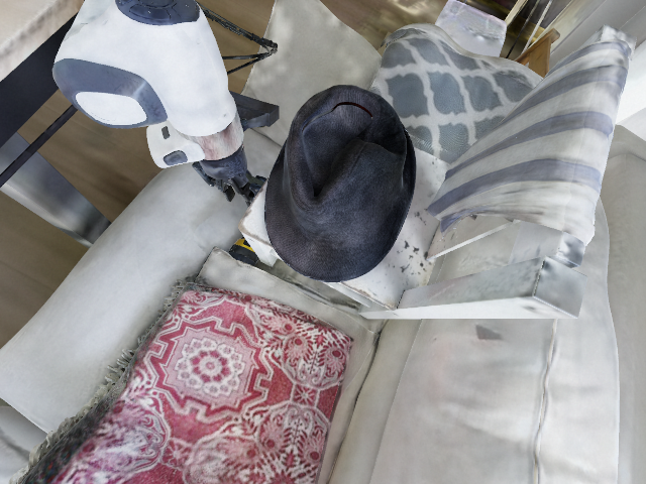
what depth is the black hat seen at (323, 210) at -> 12 inches.
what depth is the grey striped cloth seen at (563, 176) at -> 8 inches.
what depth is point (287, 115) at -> 28 inches.
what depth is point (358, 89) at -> 13 inches.
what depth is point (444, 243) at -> 16 inches.
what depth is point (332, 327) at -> 22 inches.
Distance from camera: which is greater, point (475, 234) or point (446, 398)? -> Point (446, 398).
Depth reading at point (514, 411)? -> 13 inches.
